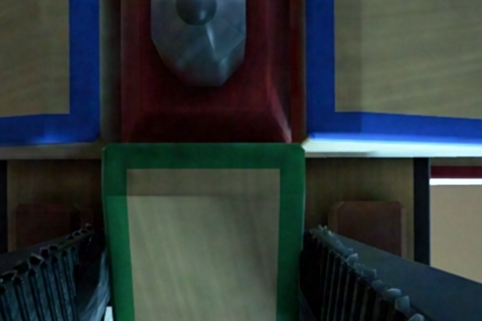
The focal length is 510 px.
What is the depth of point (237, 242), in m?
0.081
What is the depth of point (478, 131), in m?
0.086
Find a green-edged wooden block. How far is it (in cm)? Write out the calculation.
Position in the image: (187, 220)
Edge pixels: (110, 294), (297, 294)
Size in pixels = 297 - 110 = 187 px
Actual size ≈ 3.1 cm
Depth = focal length * actual size / size in pixels = 510 * 3.1 / 187 = 8.5 cm
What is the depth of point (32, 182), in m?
0.111
